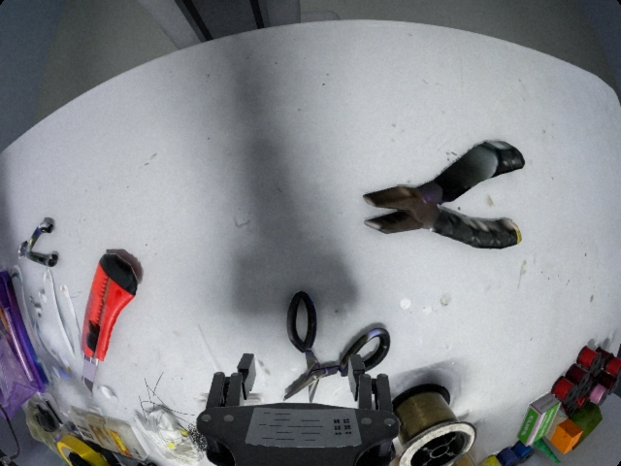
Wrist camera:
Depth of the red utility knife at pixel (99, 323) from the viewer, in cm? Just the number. 18.8
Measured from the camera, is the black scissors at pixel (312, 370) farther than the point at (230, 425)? Yes
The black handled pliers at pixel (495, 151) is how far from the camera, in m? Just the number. 0.186
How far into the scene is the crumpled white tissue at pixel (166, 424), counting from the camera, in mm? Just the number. 197
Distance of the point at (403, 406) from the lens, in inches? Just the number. 8.3
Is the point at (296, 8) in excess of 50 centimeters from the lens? No
